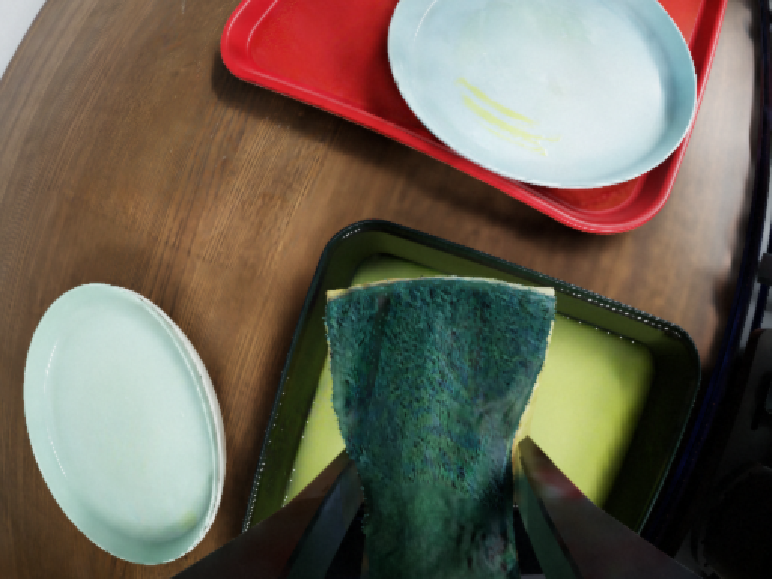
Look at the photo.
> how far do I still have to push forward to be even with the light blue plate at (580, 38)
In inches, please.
8.0 in
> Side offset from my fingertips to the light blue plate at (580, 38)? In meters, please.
right by 0.086 m
